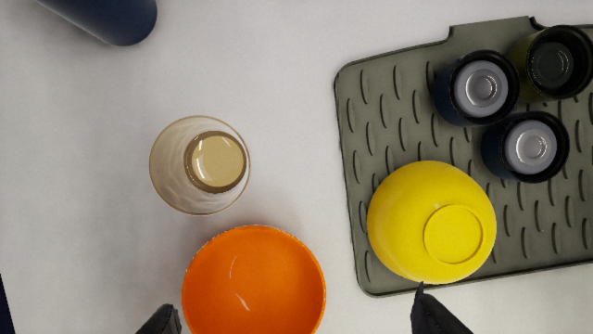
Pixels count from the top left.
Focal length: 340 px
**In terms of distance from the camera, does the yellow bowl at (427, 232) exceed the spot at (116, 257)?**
no

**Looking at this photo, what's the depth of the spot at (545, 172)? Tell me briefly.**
It's about 30.9 centimetres away.

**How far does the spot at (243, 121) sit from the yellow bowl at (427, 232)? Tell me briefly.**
Looks like 19.0 centimetres.

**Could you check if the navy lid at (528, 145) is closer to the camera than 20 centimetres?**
no

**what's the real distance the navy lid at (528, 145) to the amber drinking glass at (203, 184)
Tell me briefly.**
About 29.6 centimetres.

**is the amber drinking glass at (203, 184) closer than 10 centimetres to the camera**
no

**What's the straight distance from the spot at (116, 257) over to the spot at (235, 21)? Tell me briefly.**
roughly 24.9 centimetres

